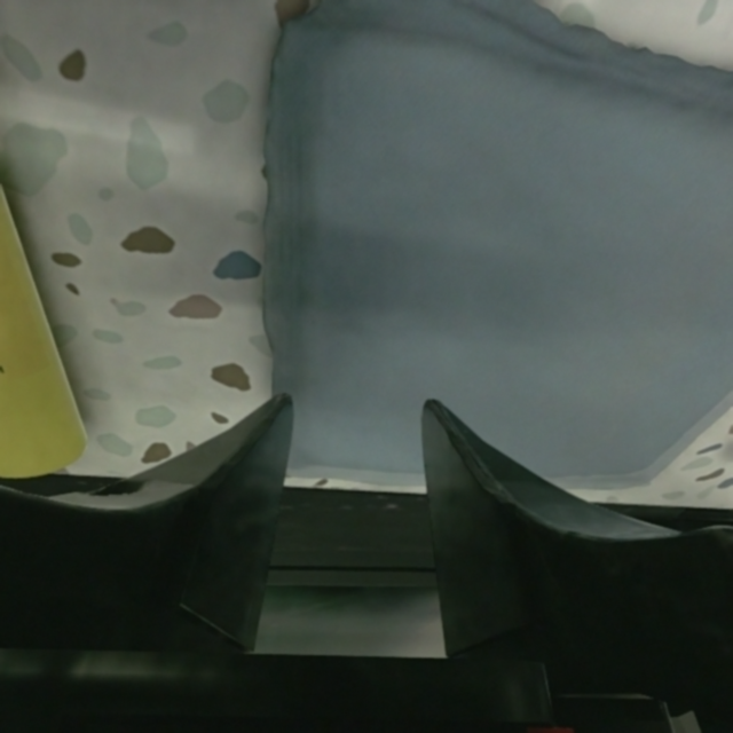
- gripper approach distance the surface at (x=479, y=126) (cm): 7
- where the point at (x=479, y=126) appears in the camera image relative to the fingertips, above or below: above
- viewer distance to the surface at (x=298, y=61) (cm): 13
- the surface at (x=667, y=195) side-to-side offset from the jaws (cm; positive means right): 11
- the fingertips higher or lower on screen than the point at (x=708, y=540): higher
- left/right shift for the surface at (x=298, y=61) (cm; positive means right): -2
